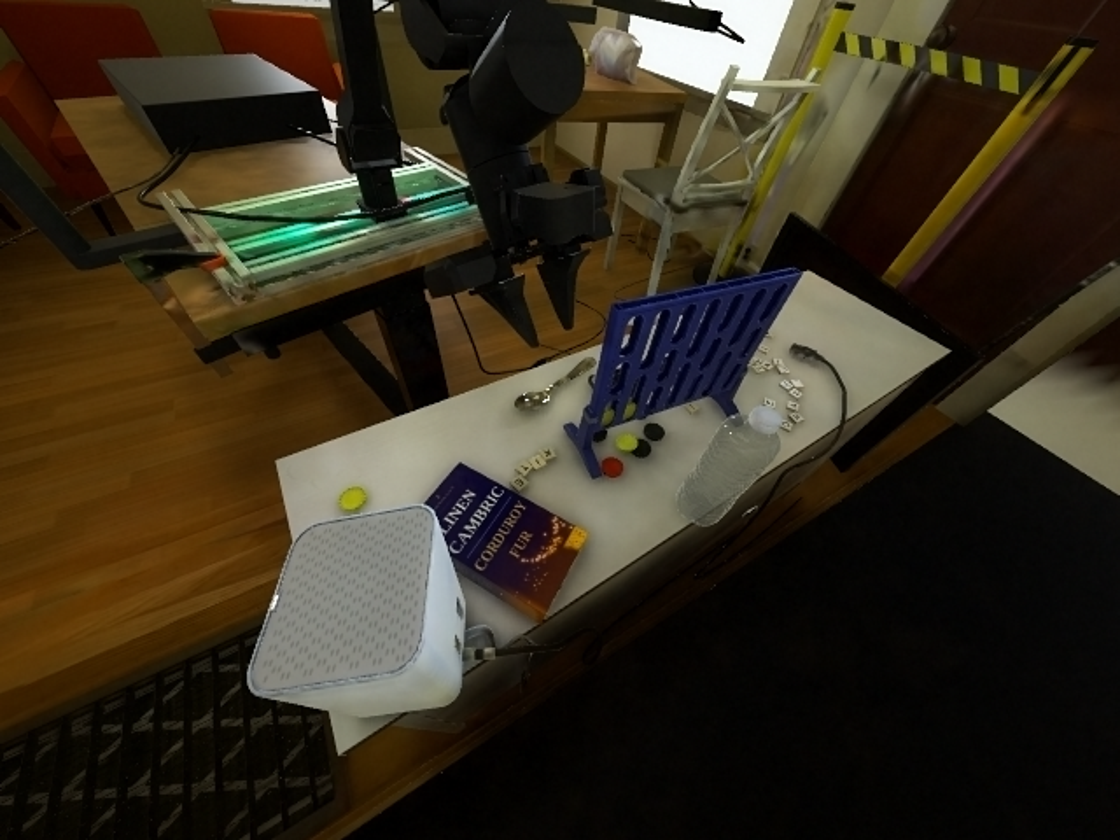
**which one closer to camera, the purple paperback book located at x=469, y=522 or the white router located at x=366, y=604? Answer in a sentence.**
Depth-wise, of the purple paperback book located at x=469, y=522 and the white router located at x=366, y=604, the nearer is the white router.

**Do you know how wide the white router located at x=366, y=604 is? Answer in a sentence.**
Edge to edge, the white router located at x=366, y=604 spans 16.1 centimetres.

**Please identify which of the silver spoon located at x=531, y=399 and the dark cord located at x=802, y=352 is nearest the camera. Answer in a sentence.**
Comparing how far the silver spoon located at x=531, y=399 and the dark cord located at x=802, y=352 are from the camera, the nearer is the silver spoon.

